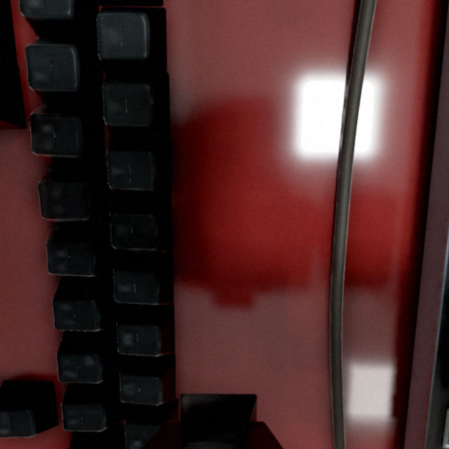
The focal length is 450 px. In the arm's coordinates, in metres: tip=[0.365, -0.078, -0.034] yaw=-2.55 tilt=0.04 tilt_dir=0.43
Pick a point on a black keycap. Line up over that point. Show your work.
Black keycap: pixel (54, 127)
Spot straight below the gripper: (223, 339)
Error right in the picture: about -0.046 m
Error up in the picture: about 0.071 m
Picture right, in the arm's axes = (cos(yaw), sin(yaw)) = (cos(-2.55), sin(-2.55)) = (-0.830, -0.558)
Picture up, in the arm's axes = (-sin(yaw), cos(yaw)) = (0.558, -0.830)
Move = error right * picture right + error up * picture up = -0.046 * (-0.830, -0.558) + 0.071 * (0.558, -0.830) = (0.078, -0.033) m
Target = tip + move = (0.365, -0.078) + (0.078, -0.033) = (0.443, -0.111) m
Distance to move = sqrt(0.078^2 + (-0.033)^2) = 0.085 m
Lined up before the move (within 0.02 m)? 0.085 >= 0.02, so no
